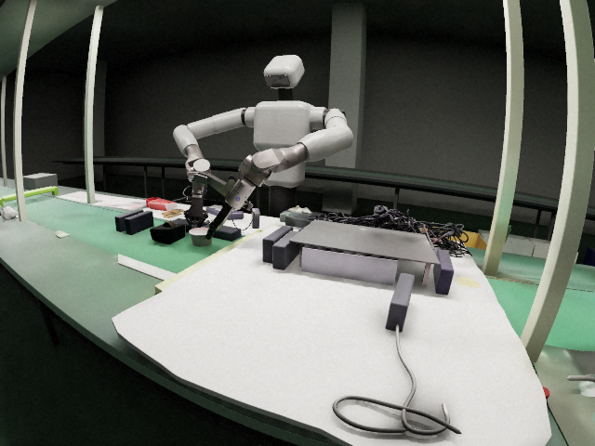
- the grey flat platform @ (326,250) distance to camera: 0.710 metres.
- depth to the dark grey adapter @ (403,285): 0.546 metres.
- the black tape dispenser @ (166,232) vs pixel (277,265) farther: The black tape dispenser @ (166,232).
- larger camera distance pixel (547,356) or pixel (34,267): Pixel (34,267).
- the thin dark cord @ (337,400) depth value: 0.328 metres.
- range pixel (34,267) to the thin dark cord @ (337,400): 0.928 metres.
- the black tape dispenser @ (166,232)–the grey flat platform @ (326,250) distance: 0.556 metres.
